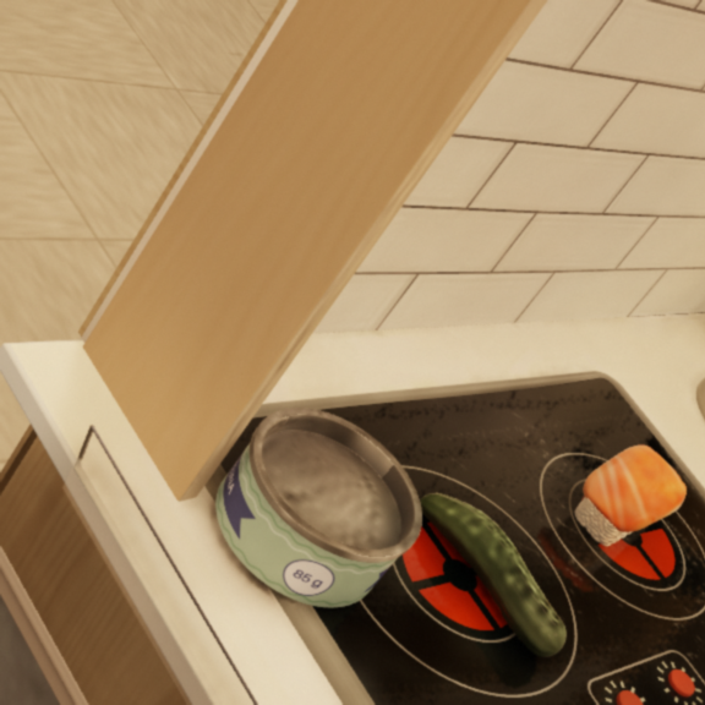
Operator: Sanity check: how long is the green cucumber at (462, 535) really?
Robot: Approximately 2.9 inches
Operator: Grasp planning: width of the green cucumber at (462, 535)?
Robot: Approximately 0.7 inches
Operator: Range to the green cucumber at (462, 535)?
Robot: Approximately 22.9 inches
